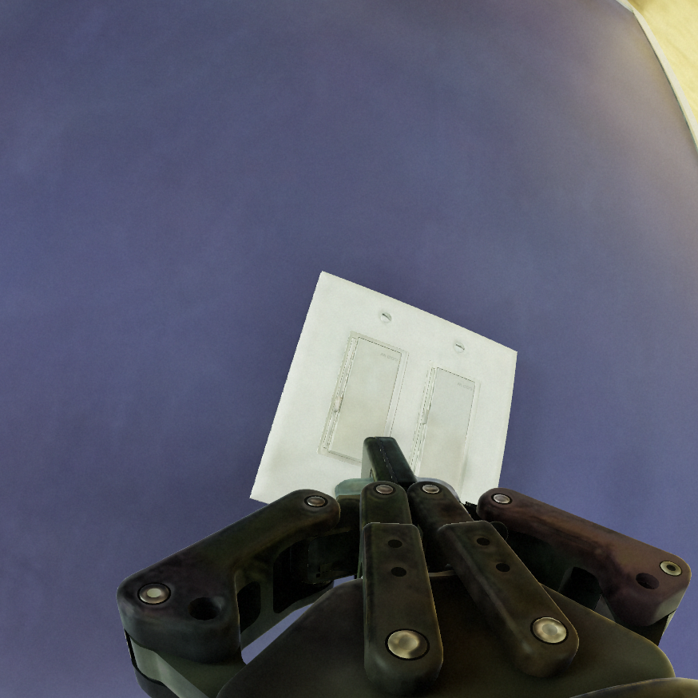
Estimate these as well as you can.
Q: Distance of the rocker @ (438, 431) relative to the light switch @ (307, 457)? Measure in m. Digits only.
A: 0.070
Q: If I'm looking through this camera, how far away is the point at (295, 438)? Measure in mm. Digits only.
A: 223
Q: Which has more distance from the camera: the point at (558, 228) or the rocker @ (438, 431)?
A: point at (558, 228)
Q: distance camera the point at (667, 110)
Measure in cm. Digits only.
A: 60.0
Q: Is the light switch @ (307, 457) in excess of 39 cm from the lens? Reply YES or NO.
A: NO
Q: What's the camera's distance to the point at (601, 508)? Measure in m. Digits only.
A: 0.280
